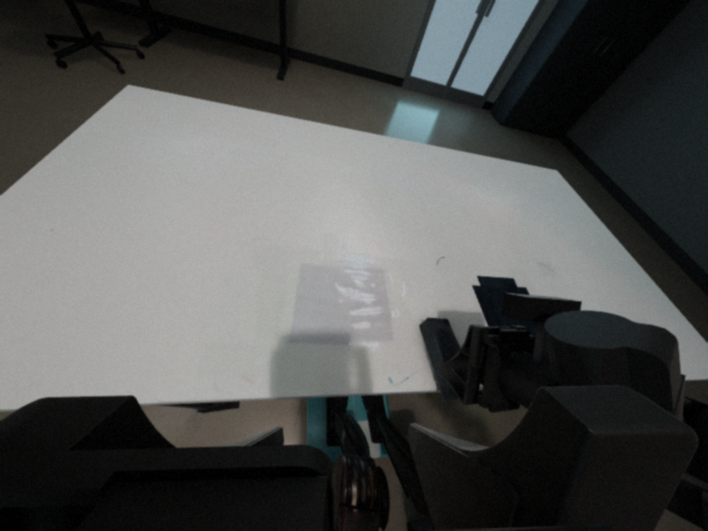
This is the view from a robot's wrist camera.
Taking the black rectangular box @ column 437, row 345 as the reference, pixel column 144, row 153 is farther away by 140 mm.
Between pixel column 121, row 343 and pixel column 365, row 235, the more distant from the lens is pixel column 365, row 235.
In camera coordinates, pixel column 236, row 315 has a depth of 376 mm.
